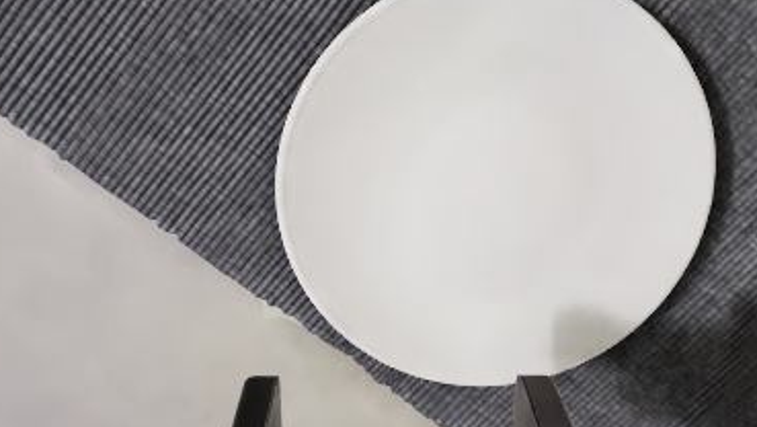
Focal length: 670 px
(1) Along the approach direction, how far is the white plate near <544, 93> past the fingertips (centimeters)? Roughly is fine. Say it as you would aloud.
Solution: nine centimetres
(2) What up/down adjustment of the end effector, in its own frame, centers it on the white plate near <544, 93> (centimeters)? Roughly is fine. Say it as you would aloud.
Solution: five centimetres up
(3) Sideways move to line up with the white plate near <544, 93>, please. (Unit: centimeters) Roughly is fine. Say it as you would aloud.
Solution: five centimetres to the right
